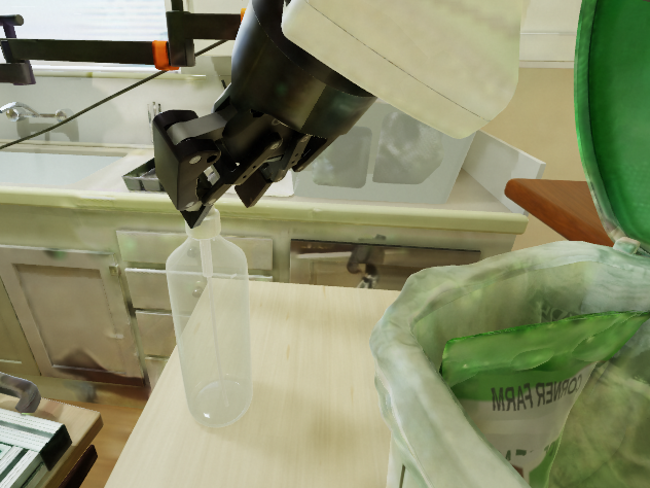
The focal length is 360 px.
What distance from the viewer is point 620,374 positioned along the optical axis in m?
0.260

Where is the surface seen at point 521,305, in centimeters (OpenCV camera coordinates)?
(12.7, 3.9, 25.8)

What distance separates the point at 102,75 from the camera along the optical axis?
3.873ft

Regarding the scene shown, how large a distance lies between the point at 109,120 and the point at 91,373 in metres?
0.942

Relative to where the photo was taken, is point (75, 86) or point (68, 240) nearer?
point (68, 240)

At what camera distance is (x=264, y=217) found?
895 mm

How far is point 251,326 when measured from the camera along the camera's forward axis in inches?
19.70

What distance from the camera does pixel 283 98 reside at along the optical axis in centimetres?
15.3

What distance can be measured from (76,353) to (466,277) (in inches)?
55.15

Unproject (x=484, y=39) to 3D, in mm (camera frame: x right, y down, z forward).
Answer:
(40, -53, 95)

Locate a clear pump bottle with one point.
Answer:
(203, 341)

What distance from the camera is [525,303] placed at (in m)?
0.258

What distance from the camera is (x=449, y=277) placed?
0.248m

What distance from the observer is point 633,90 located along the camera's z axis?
0.233 meters

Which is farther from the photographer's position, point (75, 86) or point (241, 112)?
point (75, 86)

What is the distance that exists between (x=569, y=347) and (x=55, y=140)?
169.7cm

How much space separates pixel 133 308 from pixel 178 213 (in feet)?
1.370

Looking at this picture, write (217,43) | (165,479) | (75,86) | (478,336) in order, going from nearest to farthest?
(478,336)
(165,479)
(217,43)
(75,86)
